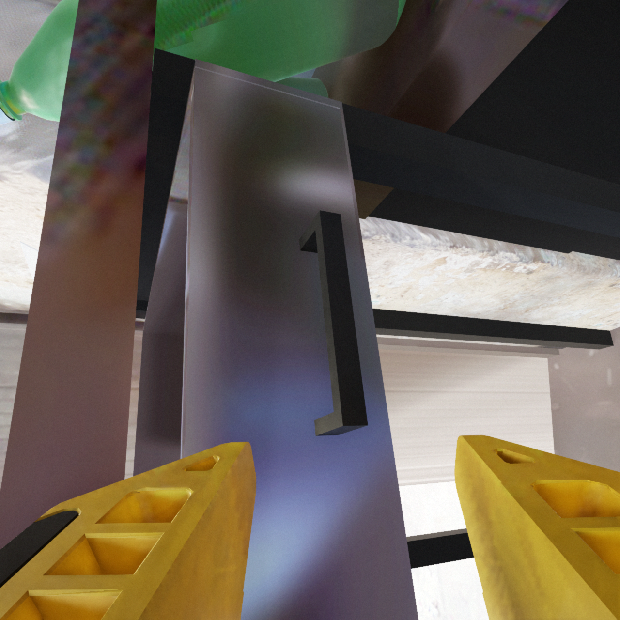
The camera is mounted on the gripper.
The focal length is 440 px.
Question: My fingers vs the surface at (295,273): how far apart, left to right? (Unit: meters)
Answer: Left: 0.019 meters.

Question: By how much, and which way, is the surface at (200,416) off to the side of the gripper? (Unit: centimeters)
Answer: Left: 5.0 centimeters.

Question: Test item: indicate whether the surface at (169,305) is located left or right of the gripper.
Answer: Left.

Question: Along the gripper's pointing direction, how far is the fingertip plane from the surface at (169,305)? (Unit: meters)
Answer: About 0.360 meters.

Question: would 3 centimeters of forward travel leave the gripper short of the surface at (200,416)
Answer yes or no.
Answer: Yes.

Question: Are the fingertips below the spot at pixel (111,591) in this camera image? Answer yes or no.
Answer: No.

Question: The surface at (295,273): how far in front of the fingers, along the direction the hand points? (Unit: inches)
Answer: About 4.5 inches.

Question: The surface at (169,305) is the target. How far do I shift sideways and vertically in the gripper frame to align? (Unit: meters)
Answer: Left: 0.177 meters, down: 0.148 meters.

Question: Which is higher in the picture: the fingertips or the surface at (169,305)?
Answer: The surface at (169,305).

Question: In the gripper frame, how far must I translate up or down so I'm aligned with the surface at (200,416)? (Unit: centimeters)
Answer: Down: 3.5 centimeters.

